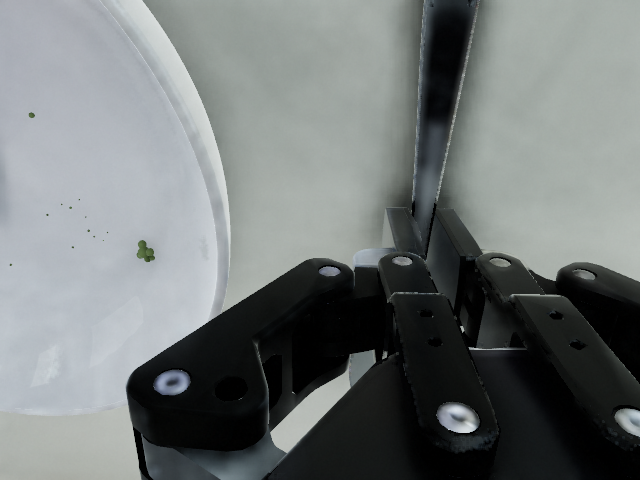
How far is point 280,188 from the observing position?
0.583 ft

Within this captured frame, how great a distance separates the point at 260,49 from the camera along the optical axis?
0.15 metres

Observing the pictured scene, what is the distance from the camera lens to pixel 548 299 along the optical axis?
10.4cm

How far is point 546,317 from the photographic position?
9.8cm

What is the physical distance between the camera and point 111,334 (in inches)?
7.49

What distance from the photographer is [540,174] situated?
161 mm

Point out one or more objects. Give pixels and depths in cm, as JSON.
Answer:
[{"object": "silver spoon", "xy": [453, 43], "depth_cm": 13.5}]

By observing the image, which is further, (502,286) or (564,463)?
(502,286)

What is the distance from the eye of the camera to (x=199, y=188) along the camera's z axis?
15.3 cm

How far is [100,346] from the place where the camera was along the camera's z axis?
0.19 meters

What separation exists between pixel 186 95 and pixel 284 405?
0.229 ft

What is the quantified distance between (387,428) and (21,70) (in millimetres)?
150

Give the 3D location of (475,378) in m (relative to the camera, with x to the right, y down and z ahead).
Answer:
(0.024, 0.022, 0.082)

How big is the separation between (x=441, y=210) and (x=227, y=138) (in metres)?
0.07

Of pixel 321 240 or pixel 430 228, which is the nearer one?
pixel 430 228

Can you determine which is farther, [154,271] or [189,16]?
[154,271]

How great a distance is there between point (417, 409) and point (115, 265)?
0.15 m

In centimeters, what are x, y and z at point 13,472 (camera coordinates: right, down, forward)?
(-19.5, 14.8, 33.1)
